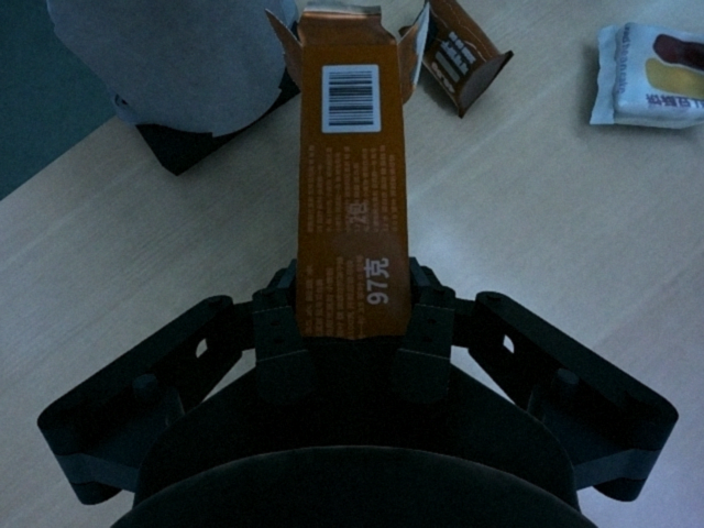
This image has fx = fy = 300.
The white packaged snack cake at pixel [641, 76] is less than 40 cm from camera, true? Yes
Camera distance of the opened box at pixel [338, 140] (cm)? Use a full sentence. Judging by eye, the opened box at pixel [338, 140] is 14.3 cm from the camera.
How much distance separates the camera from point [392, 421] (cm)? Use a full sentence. The distance from the camera to point [392, 421] comes out to 6.1 cm.
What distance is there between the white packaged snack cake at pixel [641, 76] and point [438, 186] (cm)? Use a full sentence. The straight-line distance between the white packaged snack cake at pixel [641, 76] and point [438, 186] is 17.6 cm.
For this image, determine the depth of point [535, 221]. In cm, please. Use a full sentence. The distance between the lens and point [535, 221] is 25.8 cm.
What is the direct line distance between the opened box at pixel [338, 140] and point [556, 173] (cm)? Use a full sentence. The actual distance between the opened box at pixel [338, 140] and point [556, 173] is close to 22.3 cm.
